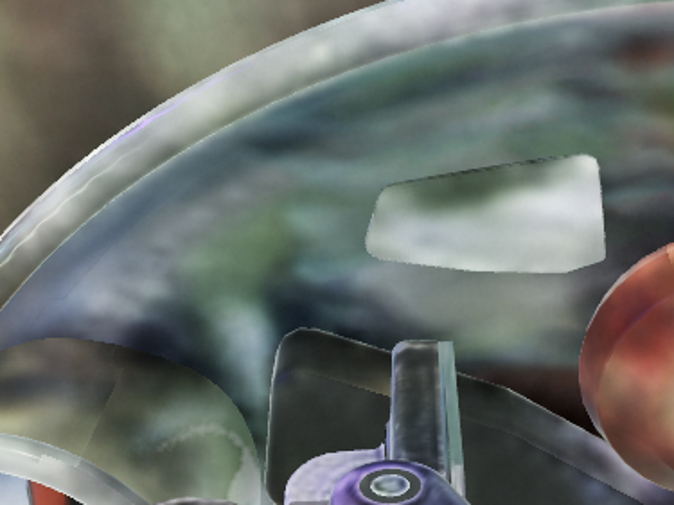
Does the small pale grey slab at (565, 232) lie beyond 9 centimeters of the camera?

Yes.

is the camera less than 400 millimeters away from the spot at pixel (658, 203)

Yes.

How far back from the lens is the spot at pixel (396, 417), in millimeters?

About 141 millimeters.

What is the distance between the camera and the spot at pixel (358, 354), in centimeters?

About 20.0 centimeters.

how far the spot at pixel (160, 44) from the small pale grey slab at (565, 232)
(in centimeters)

About 7.0 centimeters.

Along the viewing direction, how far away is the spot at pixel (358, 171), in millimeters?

About 183 millimeters.

